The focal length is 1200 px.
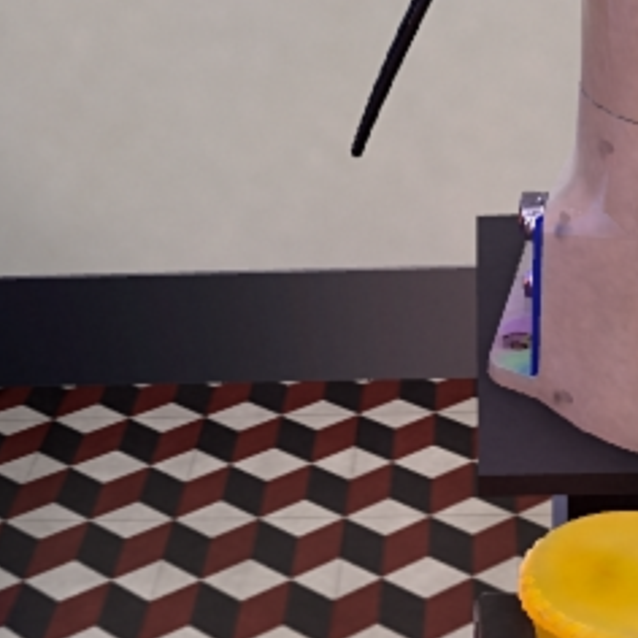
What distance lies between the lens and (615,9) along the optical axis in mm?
434

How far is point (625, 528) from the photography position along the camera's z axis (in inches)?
6.30

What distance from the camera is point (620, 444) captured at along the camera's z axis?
0.503 m

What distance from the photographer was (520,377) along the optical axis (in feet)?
1.778

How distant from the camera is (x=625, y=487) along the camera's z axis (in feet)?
1.623

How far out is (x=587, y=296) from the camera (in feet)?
1.627

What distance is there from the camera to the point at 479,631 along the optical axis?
0.148m

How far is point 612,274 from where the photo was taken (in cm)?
48.2

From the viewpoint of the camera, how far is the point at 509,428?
524 mm
